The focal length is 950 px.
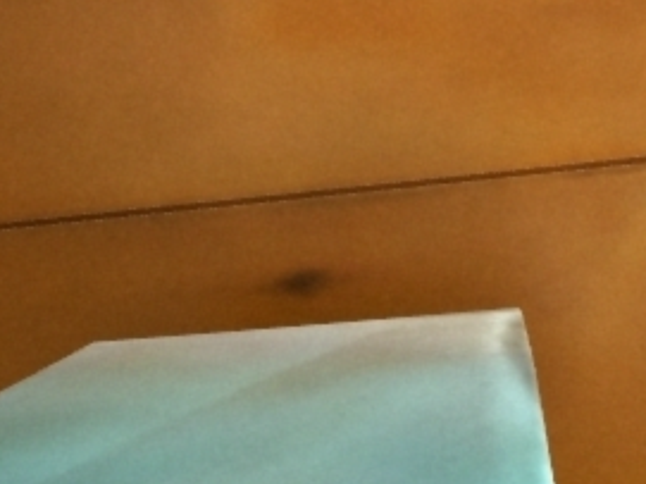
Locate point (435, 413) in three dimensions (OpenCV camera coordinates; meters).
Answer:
(0.017, 0.027, 0.145)

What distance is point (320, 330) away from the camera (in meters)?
0.23

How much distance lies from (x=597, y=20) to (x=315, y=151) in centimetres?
8.9

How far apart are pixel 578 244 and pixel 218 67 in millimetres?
115

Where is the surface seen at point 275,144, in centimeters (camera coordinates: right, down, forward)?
(-1.3, -2.8, 28.7)

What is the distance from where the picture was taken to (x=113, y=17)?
0.29m

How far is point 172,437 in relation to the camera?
15.2 cm

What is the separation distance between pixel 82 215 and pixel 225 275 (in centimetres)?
4.5

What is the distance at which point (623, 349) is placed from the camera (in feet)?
0.91

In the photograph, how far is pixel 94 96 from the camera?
29.5 cm

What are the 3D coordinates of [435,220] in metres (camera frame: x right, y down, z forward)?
(0.033, -0.006, 0.281)

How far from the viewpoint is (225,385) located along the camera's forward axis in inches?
7.20

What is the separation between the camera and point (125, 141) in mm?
295

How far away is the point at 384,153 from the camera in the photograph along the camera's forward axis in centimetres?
28.2

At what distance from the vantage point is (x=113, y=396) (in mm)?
186

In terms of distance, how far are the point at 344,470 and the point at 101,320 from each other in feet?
0.62
